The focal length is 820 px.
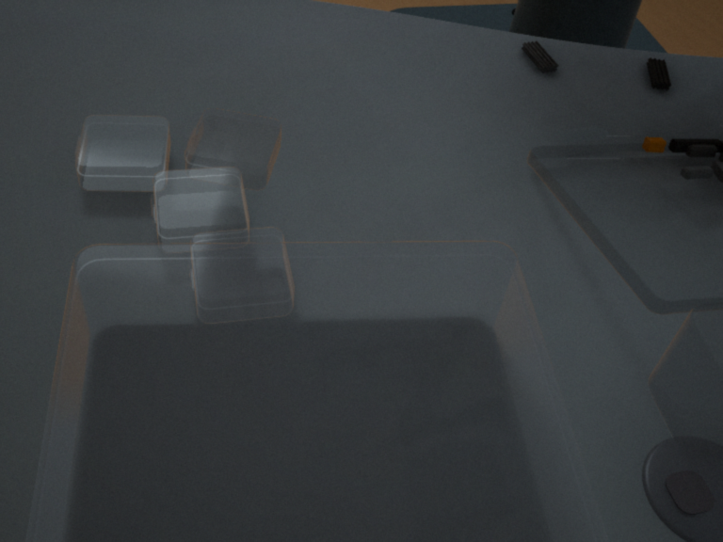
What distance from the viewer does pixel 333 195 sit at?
52.5cm

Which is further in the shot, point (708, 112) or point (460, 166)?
point (708, 112)

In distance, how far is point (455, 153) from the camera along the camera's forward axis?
22.30 inches

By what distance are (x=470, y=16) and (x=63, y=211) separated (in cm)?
109.8

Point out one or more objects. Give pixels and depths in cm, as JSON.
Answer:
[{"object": "clear plastic box", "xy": [213, 136], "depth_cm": 52.1}]

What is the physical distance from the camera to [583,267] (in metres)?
0.504

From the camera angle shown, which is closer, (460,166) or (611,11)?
(460,166)

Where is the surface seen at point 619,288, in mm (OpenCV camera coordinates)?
(157, 11, 496)

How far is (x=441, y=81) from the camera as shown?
24.55 inches

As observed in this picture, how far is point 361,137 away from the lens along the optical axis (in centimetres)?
56.8

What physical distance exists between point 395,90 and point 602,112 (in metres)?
0.158

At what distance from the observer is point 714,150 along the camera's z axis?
0.574 metres

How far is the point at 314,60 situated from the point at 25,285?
0.937 feet

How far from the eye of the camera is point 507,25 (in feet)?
4.691

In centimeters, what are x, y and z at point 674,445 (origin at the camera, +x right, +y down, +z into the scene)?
(16.2, 9.0, 42.1)

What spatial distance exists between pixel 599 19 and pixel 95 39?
77.2cm

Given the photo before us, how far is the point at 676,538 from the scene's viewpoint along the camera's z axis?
1.275ft

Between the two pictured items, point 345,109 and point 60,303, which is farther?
point 345,109
